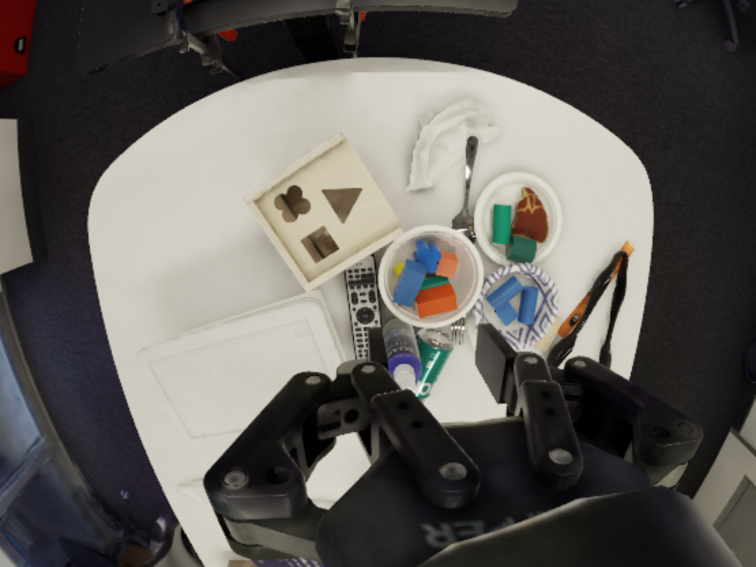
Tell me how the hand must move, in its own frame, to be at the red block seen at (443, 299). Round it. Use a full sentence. Move the gripper 9 centimeters to the right, 10 centimeters down and 35 centimeters forward.
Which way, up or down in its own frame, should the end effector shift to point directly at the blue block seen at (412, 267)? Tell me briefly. It's down in the gripper's frame.
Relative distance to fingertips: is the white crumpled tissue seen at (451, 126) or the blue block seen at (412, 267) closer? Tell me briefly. I'd say the blue block.
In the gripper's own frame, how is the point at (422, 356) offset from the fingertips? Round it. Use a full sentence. You'd move 7 centimeters to the right, 19 centimeters down and 35 centimeters forward.
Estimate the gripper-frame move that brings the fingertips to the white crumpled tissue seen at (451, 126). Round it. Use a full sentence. Move 9 centimeters to the right, 15 centimeters up and 36 centimeters forward.
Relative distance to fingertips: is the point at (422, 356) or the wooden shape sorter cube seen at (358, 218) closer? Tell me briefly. I'd say the wooden shape sorter cube seen at (358, 218).
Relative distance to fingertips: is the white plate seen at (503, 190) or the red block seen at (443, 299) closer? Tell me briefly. I'd say the red block.
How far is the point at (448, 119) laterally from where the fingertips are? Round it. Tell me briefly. Estimate: 9 centimeters to the right.
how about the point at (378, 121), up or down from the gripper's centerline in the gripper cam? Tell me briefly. Up in the wrist-cam view.
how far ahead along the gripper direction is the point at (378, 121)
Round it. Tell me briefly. It's 41 centimeters.
